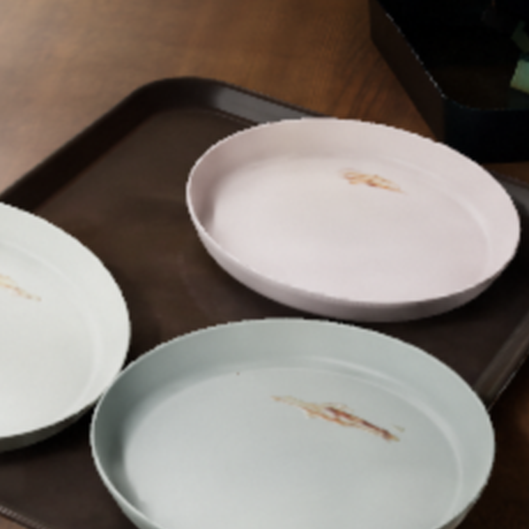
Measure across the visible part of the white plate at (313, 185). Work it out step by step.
Real size ≈ 18.2 cm
Opposite edges: (193, 220), (519, 220)
Apparent size = 519 − 193 = 326 px
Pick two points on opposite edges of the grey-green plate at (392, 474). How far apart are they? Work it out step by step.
Real size ≈ 18.6 cm
Opposite edges: (92, 445), (494, 445)
Apparent size = 494 − 92 = 402 px
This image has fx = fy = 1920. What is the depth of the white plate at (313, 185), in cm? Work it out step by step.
Distance = focal length × real size / apparent size = 1920 × 18.2 / 326 = 107.2 cm
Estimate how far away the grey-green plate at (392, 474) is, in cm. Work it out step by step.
Distance = focal length × real size / apparent size = 1920 × 18.6 / 402 = 88.8 cm
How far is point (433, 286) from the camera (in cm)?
103.7
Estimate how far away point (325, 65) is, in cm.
126.0
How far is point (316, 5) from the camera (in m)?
1.333
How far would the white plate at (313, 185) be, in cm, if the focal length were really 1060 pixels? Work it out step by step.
Distance = focal length × real size / apparent size = 1060 × 18.2 / 326 = 59.2 cm
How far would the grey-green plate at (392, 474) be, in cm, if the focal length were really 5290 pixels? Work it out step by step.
Distance = focal length × real size / apparent size = 5290 × 18.6 / 402 = 244.8 cm
